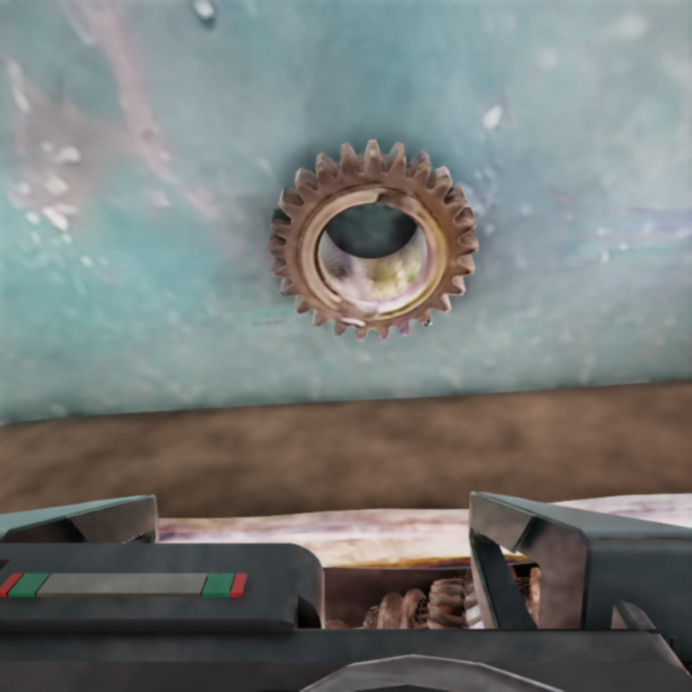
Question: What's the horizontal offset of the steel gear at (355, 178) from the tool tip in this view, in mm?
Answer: right: 11 millimeters

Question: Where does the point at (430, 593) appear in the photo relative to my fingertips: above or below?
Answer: below

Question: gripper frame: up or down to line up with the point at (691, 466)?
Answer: down

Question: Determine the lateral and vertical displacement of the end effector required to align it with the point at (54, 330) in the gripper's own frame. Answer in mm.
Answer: left: 126 millimeters and up: 28 millimeters

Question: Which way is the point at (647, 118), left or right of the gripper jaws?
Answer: right

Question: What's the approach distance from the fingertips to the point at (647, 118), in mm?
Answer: 93 millimeters

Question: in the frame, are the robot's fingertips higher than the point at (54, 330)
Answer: no

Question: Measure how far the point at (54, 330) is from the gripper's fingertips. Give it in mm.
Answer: 186 millimeters

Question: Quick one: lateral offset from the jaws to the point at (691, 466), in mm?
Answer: right: 145 millimeters

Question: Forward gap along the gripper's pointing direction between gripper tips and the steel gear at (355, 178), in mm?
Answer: 64 millimeters

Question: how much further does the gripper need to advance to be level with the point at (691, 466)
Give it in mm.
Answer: 81 millimeters

